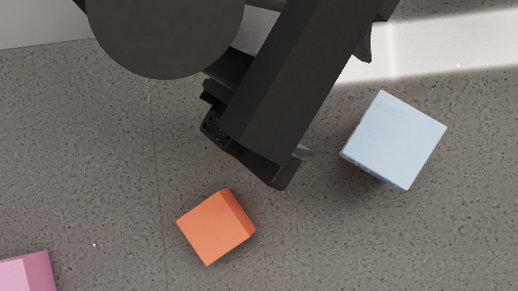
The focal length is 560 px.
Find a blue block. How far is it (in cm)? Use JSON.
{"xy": [383, 151], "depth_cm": 41.7}
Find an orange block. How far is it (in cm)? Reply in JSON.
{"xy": [221, 229], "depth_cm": 55.4}
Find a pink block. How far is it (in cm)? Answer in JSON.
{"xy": [36, 276], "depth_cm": 60.6}
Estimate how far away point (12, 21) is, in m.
1.548
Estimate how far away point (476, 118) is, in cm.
56.3
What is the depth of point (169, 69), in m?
0.208
